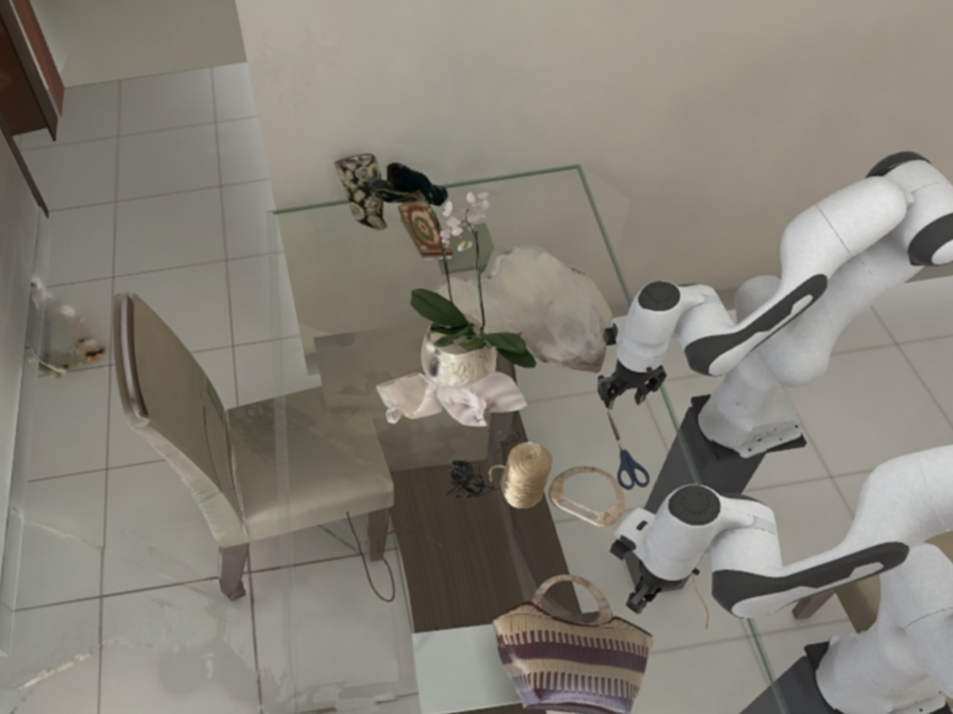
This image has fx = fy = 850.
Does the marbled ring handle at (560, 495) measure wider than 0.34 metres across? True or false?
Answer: false
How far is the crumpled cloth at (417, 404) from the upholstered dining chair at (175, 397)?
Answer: approx 0.60 metres
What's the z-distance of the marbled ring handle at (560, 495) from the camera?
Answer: 1.89 metres, roughly.
